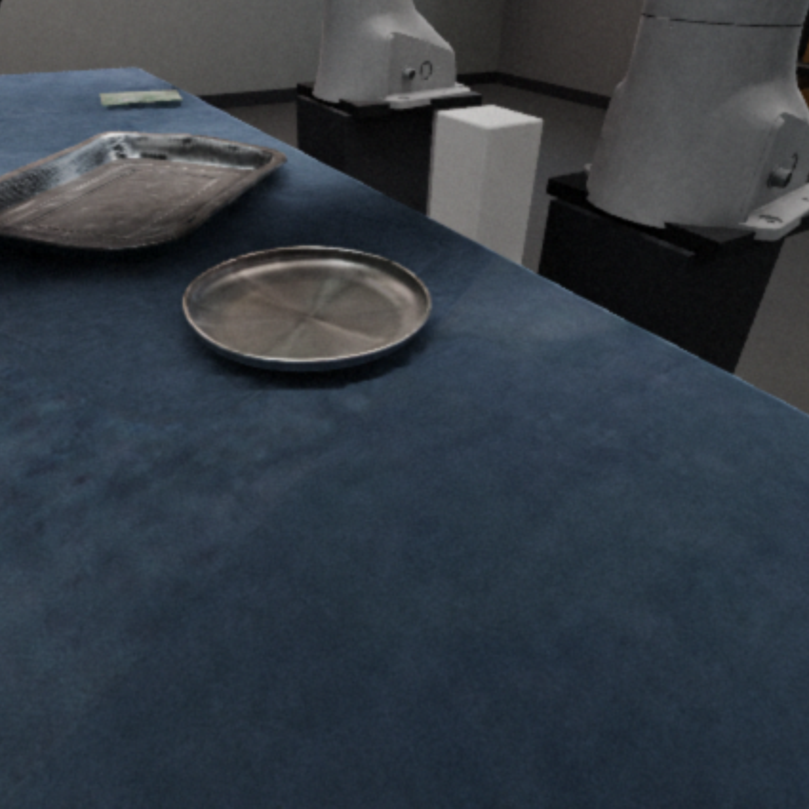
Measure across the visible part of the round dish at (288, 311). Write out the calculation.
Physical size ≈ 13.9 cm
Opposite edges: (183, 308), (431, 308)
Apparent size = 431 − 183 = 248 px
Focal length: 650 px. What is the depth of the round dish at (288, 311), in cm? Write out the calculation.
Distance from the camera = focal length × physical size ÷ apparent size = 650 × 13.9 ÷ 248 = 36.4 cm
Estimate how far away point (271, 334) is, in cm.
35.3
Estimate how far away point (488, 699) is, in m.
0.186
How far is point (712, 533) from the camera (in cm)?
24.3
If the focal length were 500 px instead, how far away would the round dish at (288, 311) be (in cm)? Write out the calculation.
Distance from the camera = focal length × physical size ÷ apparent size = 500 × 13.9 ÷ 248 = 28.0 cm
